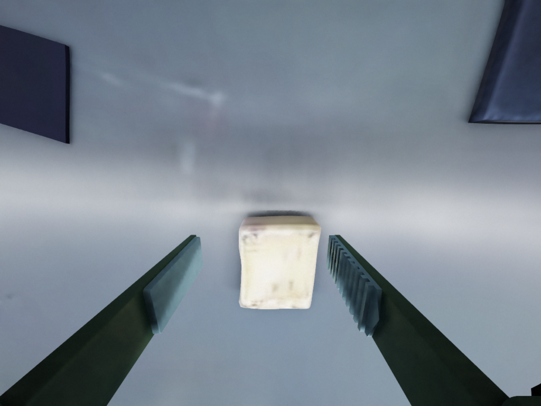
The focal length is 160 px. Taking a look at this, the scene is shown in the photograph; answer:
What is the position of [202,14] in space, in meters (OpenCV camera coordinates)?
(-0.054, -0.148, 0.127)

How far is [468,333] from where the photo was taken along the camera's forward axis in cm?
20.4

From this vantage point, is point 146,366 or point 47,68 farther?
point 146,366

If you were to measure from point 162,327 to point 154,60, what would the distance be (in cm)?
19.1

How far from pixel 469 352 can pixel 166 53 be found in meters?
0.48

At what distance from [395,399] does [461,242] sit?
10.01 inches

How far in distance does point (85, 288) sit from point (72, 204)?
104 millimetres

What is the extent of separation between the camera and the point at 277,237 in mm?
143

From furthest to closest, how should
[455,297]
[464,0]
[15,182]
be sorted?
[455,297] → [15,182] → [464,0]

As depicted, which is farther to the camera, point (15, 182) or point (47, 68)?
point (15, 182)

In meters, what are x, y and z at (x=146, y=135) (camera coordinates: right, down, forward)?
(-0.114, -0.063, 0.149)

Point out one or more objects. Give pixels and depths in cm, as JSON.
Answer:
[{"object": "cream block", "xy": [271, 280], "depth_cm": 15.7}]

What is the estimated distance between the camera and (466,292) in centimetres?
18.9

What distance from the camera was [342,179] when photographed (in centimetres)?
15.8

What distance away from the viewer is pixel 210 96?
141mm

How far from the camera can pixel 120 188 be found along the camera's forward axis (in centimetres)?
16.1

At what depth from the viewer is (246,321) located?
20.2 cm

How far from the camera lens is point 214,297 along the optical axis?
193 mm
